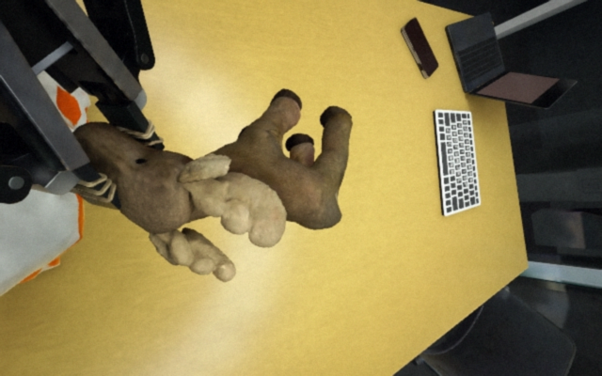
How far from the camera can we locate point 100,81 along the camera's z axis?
14.2 cm

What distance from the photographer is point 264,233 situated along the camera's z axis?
0.17 metres

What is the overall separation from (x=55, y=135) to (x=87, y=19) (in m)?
0.05

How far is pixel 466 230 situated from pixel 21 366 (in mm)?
999

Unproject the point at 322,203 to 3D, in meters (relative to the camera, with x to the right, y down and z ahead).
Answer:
(0.016, 0.012, 0.221)

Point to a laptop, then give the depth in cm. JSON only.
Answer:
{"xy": [478, 55], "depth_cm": 96.4}

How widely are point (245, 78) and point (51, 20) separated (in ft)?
1.43

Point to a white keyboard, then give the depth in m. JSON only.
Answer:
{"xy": [451, 170], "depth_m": 0.841}

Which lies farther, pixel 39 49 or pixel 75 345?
pixel 75 345

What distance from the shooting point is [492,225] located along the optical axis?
0.98 m

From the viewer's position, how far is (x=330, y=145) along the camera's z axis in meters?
0.27

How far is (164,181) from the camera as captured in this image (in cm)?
15.7

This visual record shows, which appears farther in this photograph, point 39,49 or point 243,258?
point 243,258

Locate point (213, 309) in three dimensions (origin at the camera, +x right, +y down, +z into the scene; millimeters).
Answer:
(-142, 197, 473)

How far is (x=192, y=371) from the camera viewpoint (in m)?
0.45

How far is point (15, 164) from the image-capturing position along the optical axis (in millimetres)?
114

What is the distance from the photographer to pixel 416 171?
2.544 feet

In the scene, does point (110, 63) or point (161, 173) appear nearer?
point (110, 63)

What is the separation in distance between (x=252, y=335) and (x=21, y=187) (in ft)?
1.54
